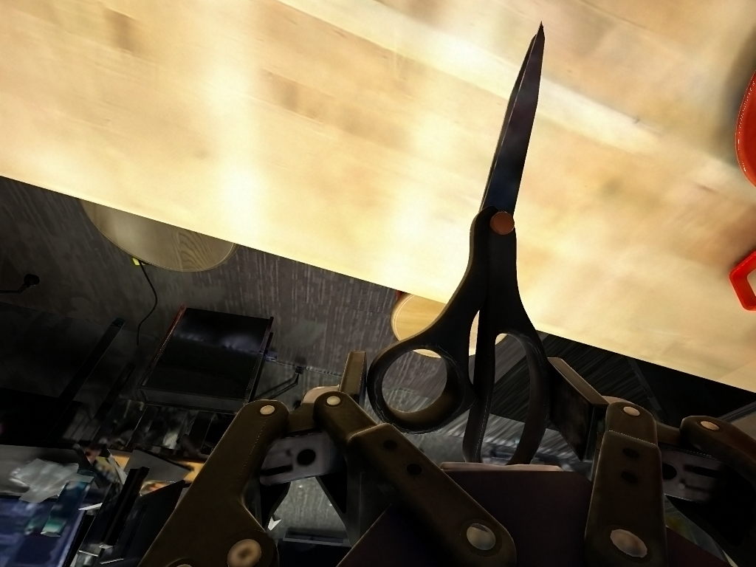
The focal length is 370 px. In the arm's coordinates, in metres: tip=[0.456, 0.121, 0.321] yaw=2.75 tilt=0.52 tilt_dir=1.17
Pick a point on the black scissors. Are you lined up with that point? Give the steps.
Black scissors: pixel (500, 196)
Going straight down, the gripper lands at: (420, 130)
Gap right in the image ≈ 0.016 m
Gap up in the image ≈ 0.060 m (as if seen from straight overhead; perspective puts the point's pixel below the landing spot)
Image right, in the arm's axes = (cos(yaw), sin(yaw)) = (cos(2.75), sin(2.75)) = (-0.924, 0.382)
Image up, in the arm's axes = (-sin(yaw), cos(yaw)) = (-0.382, -0.924)
Move = gap right × image right + gap up × image up = 0.016 × (-0.924, 0.382) + 0.060 × (-0.382, -0.924) = (-0.038, -0.049) m
New position = tip + move = (0.456, 0.121) + (-0.038, -0.049) = (0.418, 0.072) m
Length of the move = √((-0.038)² + (-0.049)²) = 0.062 m
Lined up (within 0.02 m)? 0.062 ≥ 0.02, so no
